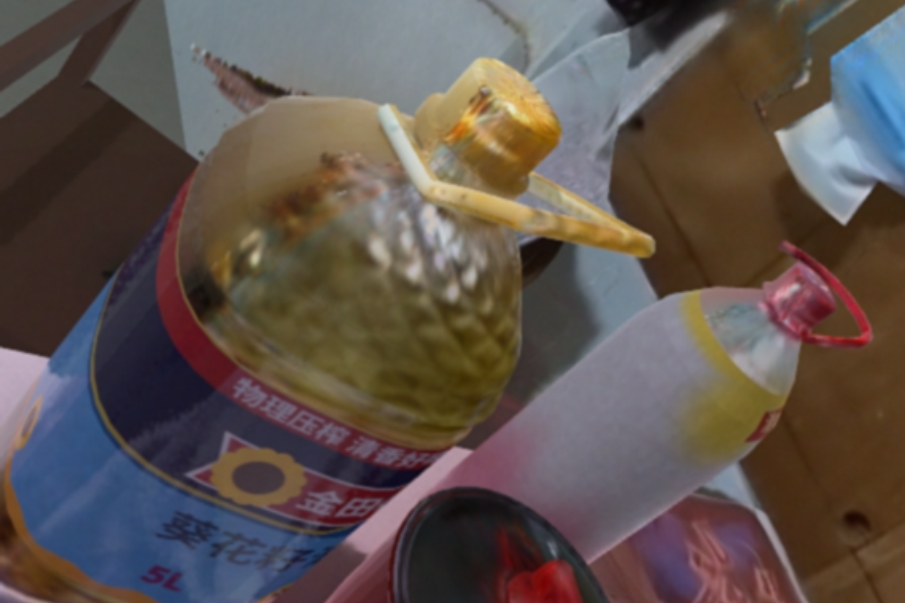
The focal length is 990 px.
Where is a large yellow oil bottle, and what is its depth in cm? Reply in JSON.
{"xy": [234, 427], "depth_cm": 37.8}
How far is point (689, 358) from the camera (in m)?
0.540
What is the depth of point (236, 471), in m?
0.393
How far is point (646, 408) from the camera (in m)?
0.549
